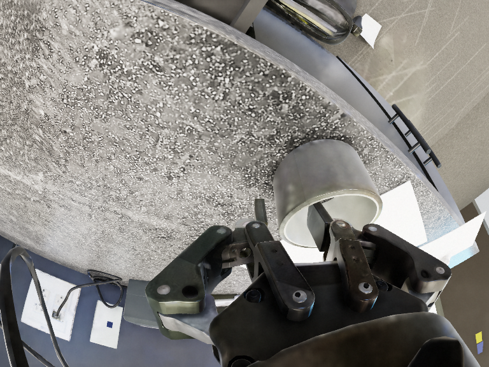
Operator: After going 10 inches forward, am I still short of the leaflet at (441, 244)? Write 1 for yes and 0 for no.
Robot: 0
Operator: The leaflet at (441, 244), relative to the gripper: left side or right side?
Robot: Right, judging by the image.
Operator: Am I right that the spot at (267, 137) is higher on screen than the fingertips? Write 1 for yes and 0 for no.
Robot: 1.
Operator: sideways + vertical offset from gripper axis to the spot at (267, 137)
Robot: Just 0.5 inches to the left and 2.0 inches up.
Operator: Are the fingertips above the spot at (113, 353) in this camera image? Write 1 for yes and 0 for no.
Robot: 1.
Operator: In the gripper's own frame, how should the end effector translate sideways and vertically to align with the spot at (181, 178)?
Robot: To center the spot at (181, 178) on the tool axis, the gripper moves 3.4 inches to the left and 0.5 inches up.
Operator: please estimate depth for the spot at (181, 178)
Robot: 8.1 inches, roughly.
